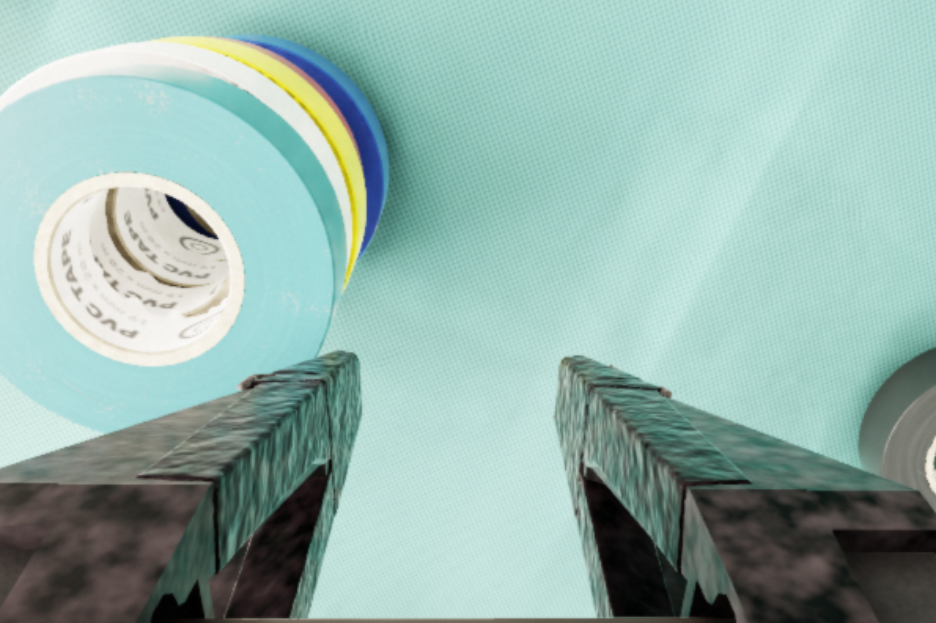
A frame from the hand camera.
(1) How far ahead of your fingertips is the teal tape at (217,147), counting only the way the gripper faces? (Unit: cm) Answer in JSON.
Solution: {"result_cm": 1.5}
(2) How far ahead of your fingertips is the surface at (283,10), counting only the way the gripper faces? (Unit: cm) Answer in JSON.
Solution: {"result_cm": 12.1}
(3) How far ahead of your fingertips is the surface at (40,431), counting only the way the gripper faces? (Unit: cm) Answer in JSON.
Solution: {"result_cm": 9.8}
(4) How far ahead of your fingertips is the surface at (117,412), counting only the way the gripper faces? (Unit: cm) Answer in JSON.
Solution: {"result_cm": 0.6}
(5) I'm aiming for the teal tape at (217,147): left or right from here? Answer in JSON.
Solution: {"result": "left"}
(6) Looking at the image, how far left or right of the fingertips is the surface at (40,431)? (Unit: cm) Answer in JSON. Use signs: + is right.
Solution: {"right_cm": -13.9}
